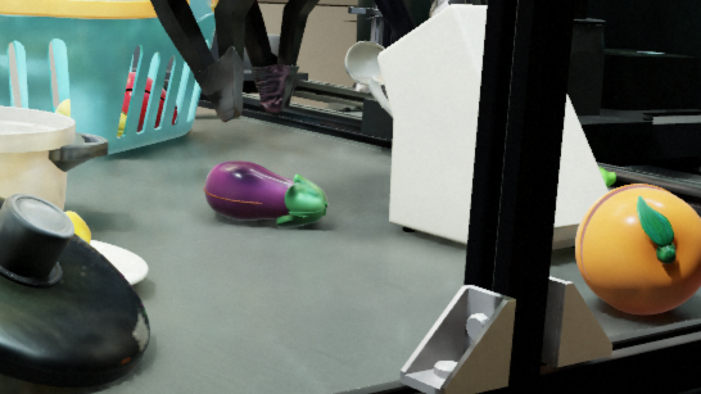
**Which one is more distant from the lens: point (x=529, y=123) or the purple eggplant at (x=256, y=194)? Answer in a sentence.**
Between point (x=529, y=123) and the purple eggplant at (x=256, y=194), the more distant from the lens is the purple eggplant at (x=256, y=194).

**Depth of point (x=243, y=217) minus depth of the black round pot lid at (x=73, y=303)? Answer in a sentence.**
The difference in camera distance, point (x=243, y=217) minus the black round pot lid at (x=73, y=303), is 27.4cm.

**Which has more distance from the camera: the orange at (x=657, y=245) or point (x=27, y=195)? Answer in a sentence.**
Comparing how far point (x=27, y=195) and the orange at (x=657, y=245) are from the camera, the farther is the orange at (x=657, y=245).

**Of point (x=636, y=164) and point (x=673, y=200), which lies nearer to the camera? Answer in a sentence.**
Comparing point (x=636, y=164) with point (x=673, y=200), the nearer to the camera is point (x=673, y=200).

